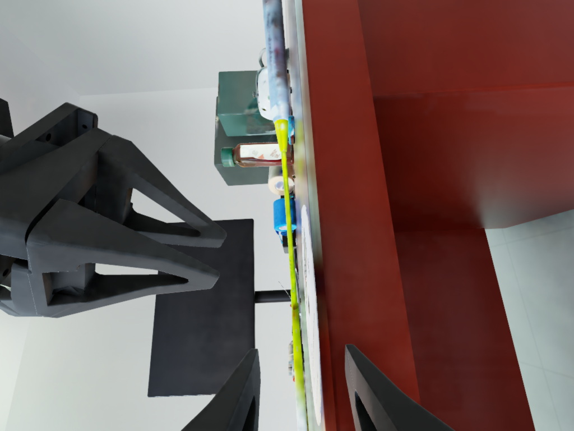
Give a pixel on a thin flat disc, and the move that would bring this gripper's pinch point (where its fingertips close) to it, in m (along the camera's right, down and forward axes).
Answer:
(319, 389), offset (0.007, 0.013, 0.003)

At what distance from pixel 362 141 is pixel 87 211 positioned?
0.470ft

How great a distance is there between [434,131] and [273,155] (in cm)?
25.5

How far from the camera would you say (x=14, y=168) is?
0.333 feet

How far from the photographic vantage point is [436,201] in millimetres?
581

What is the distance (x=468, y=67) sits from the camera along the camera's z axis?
0.25 metres

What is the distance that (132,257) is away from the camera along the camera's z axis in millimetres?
112

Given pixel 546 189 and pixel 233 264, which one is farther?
pixel 233 264

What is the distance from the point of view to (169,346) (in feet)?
2.38

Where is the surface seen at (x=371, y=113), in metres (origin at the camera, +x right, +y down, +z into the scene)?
(0.053, -0.063, 0.162)

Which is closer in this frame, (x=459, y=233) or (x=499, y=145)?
(x=499, y=145)

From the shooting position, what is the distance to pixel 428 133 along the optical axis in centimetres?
31.1

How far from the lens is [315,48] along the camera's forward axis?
0.581ft

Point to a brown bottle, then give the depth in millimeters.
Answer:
(271,152), 467 millimeters

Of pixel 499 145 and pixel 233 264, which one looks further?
pixel 233 264

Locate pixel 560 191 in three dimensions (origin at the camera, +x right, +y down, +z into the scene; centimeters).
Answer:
(58.0, -5.2, 55.1)

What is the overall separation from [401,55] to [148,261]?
286mm

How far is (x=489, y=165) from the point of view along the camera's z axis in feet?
1.34

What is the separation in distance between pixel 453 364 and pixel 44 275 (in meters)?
1.02
